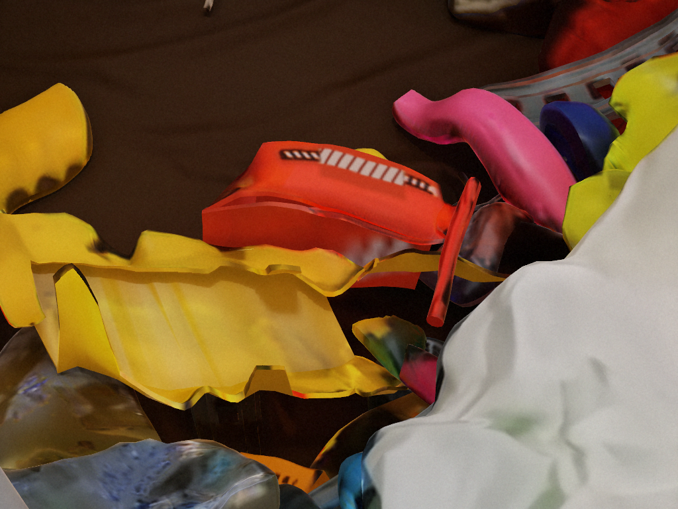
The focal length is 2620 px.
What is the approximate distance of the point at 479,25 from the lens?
3.763 ft

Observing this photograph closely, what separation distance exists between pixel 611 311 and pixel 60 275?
206mm

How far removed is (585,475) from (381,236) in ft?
0.61

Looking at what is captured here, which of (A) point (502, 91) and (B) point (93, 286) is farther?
(A) point (502, 91)

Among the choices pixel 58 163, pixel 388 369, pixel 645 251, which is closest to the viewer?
pixel 645 251

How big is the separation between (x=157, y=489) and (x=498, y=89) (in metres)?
0.32

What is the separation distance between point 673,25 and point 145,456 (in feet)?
1.20

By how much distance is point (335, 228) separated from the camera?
1.01m

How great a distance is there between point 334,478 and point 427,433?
0.143 ft

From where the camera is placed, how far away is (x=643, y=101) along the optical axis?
42.24 inches

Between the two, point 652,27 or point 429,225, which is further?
point 652,27

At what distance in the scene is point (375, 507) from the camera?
2.845ft

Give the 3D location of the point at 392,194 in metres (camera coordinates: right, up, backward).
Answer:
(0.021, 0.023, -1.002)

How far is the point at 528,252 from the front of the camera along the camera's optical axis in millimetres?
1034

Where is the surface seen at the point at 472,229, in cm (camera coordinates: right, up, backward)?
(5.3, 1.0, -104.5)

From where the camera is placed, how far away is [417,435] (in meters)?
0.88

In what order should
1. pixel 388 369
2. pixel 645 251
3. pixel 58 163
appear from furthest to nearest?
pixel 58 163 → pixel 388 369 → pixel 645 251

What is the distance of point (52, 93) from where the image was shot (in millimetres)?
1089

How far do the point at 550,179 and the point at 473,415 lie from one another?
19.8 centimetres

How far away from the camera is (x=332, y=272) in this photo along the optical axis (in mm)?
1000

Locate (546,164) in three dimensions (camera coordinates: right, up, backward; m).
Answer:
(0.084, 0.036, -1.055)

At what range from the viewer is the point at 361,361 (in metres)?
1.00

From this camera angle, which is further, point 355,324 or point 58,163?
point 58,163
